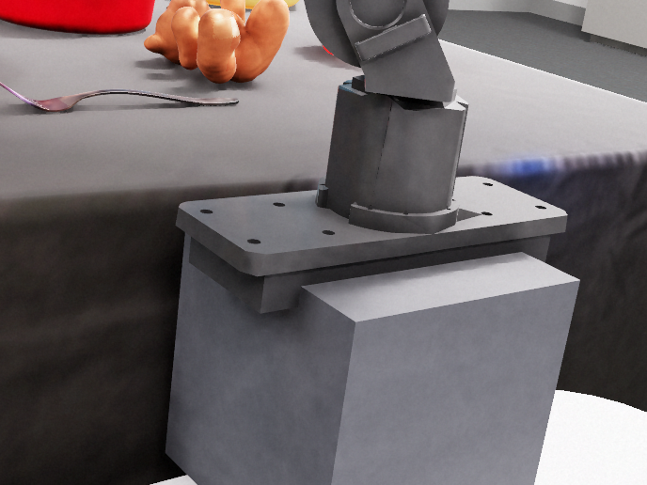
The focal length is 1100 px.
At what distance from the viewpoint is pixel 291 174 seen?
2.081ft

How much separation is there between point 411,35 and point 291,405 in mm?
173

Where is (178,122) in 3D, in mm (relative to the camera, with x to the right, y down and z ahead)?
(-94, -78, 712)

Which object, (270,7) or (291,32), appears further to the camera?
(291,32)

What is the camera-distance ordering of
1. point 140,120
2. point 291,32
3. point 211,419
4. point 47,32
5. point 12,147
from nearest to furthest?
point 211,419 < point 12,147 < point 140,120 < point 47,32 < point 291,32

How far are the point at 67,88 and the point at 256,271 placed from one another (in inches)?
14.07

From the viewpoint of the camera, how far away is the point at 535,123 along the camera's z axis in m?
0.853

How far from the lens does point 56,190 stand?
55.3cm

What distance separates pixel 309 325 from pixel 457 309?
0.066 m

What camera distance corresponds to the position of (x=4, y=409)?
557 millimetres

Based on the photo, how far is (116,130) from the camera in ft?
2.216

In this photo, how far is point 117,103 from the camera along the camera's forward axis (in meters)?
0.738

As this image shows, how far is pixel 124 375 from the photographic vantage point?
59.4 cm

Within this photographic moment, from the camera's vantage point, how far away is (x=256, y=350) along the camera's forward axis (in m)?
0.514

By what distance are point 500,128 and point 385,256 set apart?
1.151 feet

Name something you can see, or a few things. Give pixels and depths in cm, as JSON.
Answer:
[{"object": "silver fork", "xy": [43, 104], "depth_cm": 69.9}, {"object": "teddy bear", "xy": [203, 48], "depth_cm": 79.8}]

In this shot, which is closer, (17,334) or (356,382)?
(356,382)

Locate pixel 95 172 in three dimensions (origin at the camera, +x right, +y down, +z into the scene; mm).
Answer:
(-122, -38, 589)
